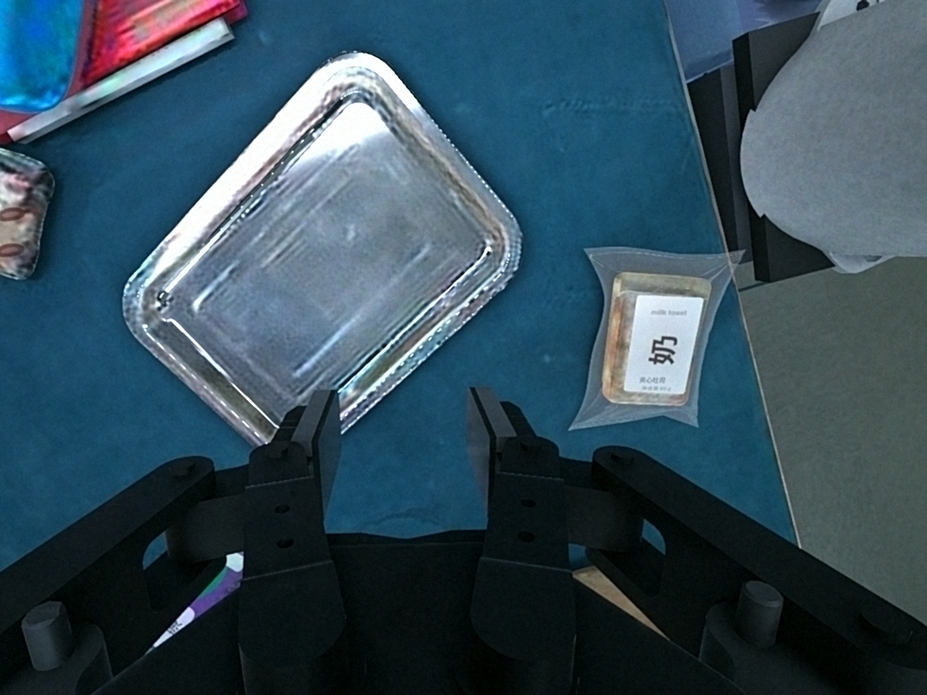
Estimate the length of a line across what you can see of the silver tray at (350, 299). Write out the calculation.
Physical span ≈ 26.2 cm
Edge pixels: (195, 393), (450, 138)
Apparent span = √((450 - 195)² + (393 - 138)²) = 361 px
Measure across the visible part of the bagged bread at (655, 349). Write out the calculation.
Physical span ≈ 12.3 cm
Edge pixels: (650, 417), (664, 252)
Apparent span = √((664 - 650)² + (417 - 252)²) = 166 px
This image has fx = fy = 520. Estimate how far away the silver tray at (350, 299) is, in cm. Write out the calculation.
Depth = focal length · physical span / apparent span = 520 · 26.2 / 361 = 37.7 cm
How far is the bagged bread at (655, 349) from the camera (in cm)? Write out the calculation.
Depth = focal length · physical span / apparent span = 520 · 12.3 / 166 = 38.5 cm
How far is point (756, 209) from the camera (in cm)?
36.8
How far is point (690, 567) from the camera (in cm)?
8.7
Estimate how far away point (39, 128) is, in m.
0.347
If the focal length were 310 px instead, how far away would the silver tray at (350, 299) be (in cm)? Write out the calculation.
Depth = focal length · physical span / apparent span = 310 · 26.2 / 361 = 22.5 cm
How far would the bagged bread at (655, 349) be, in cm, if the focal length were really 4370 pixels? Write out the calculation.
Depth = focal length · physical span / apparent span = 4370 · 12.3 / 166 = 323.8 cm
